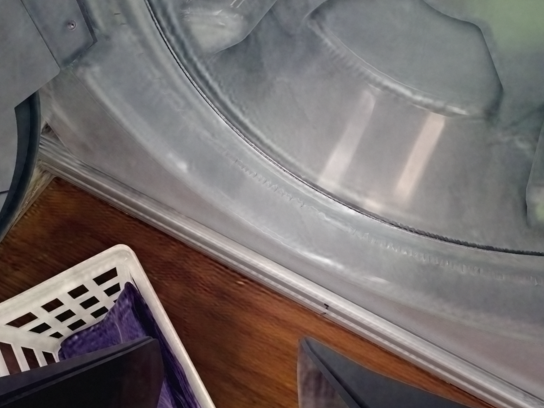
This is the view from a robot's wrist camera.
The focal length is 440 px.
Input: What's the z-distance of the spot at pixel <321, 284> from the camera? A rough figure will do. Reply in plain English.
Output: Close to 29 cm.
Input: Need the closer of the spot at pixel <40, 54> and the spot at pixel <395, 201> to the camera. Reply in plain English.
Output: The nearer one is the spot at pixel <40, 54>.
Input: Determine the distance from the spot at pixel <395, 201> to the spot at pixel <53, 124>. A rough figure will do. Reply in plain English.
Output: roughly 21 cm
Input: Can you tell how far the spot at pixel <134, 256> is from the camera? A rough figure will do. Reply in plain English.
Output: I'd estimate 27 cm.
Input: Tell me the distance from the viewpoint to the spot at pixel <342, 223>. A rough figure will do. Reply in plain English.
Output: That's 26 cm.
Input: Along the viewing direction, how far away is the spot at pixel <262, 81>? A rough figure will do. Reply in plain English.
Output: 25 cm.
